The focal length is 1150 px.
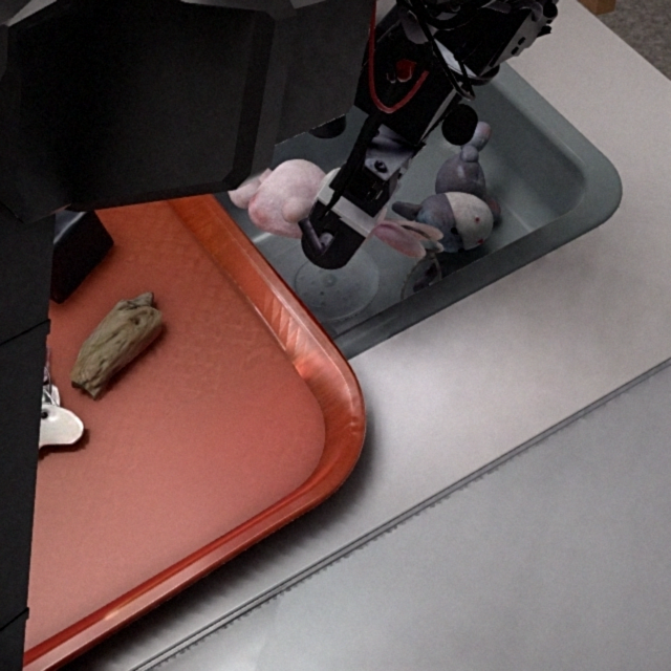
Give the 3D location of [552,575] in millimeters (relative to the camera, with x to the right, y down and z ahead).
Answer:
(97, 107, 515)

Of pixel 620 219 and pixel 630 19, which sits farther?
pixel 630 19

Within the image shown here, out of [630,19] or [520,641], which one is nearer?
[520,641]

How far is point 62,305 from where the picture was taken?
60.7cm

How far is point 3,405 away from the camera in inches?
10.16

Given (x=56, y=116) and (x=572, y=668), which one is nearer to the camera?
(x=56, y=116)

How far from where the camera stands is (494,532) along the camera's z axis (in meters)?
0.53

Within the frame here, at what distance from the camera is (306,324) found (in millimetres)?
572

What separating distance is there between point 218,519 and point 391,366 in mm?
119

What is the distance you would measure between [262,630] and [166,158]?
0.33 meters

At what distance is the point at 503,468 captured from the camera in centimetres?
54.8

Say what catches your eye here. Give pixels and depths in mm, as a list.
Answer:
- gray plush animal [463,210]: 651 mm

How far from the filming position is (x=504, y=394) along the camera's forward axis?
0.57 metres

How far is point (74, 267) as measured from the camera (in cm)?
60.4

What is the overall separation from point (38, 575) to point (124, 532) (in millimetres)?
42

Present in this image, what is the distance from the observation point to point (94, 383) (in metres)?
0.57

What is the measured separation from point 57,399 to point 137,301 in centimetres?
6.5

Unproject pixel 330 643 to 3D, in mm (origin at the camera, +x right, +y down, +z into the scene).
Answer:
(-2, 135, 503)
